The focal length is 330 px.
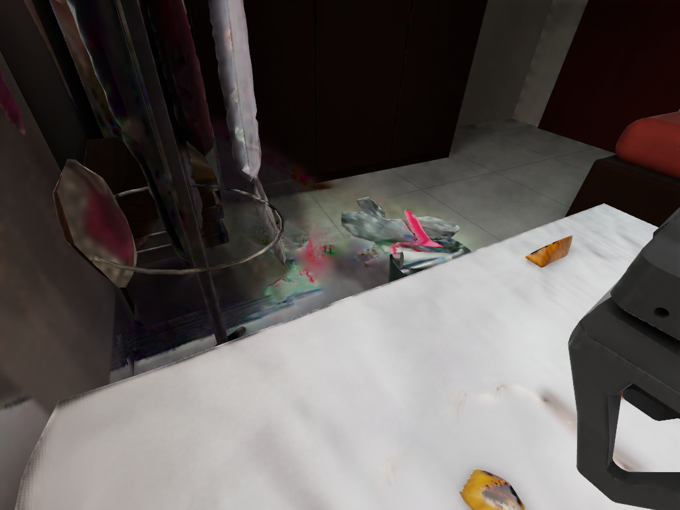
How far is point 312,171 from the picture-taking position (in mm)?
1781

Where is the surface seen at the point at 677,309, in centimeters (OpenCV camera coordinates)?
(7.2, 1.2, 7.0)

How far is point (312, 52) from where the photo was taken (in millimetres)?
1444

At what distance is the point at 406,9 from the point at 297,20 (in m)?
0.55

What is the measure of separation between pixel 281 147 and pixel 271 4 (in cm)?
56.4

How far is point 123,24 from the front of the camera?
36.8cm

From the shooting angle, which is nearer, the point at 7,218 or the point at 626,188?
the point at 7,218

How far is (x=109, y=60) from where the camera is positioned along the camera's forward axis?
376 millimetres

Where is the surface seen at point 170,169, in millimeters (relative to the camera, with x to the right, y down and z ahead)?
(-243, -124, 472)

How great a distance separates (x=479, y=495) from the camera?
0.781 ft

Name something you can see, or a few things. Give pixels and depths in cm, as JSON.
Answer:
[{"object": "elongated amber-brown chunk", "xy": [550, 257], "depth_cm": 47.2}]

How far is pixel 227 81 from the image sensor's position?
1.617 feet

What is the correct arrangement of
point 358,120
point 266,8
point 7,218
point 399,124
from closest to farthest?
point 7,218
point 266,8
point 358,120
point 399,124

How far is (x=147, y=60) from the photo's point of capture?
0.39m

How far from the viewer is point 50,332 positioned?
20.58 inches

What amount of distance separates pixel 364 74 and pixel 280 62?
434 mm

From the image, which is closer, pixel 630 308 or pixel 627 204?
pixel 630 308
